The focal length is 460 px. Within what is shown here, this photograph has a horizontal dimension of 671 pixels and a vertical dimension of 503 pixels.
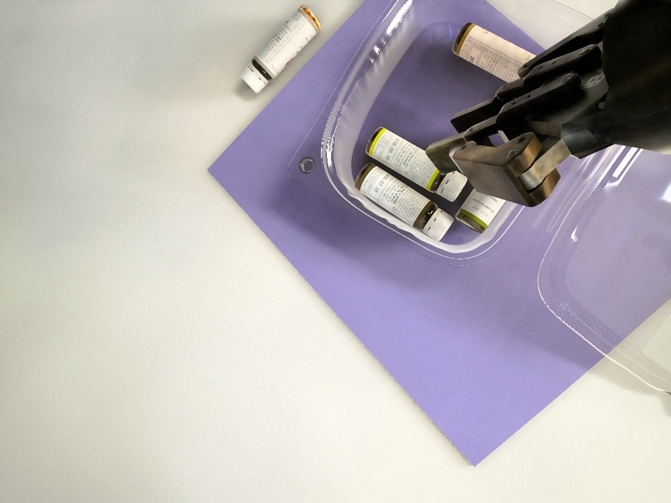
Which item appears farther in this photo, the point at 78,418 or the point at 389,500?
the point at 78,418

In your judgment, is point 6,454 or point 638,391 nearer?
point 638,391

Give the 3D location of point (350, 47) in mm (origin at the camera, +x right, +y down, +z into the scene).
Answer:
(12, -171, 390)

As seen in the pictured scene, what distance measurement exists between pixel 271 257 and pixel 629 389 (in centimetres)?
28.7

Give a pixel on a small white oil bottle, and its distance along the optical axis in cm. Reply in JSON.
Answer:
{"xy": [275, 63], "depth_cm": 38.7}

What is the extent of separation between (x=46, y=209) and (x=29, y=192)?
2.8 centimetres

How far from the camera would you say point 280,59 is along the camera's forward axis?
387 millimetres

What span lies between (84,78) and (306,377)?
360 millimetres

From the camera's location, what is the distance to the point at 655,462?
0.322m

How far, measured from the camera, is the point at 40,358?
45.0cm

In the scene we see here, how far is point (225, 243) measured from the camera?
0.410 m

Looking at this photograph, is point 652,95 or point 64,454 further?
point 64,454

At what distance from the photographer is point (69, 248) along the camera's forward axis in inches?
17.70

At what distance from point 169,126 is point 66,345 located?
23.1 cm

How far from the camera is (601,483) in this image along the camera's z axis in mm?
330

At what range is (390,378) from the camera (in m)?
0.369

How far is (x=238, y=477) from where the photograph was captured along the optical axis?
1.297 feet

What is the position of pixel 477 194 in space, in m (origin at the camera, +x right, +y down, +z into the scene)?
(0.102, -0.041, 0.335)
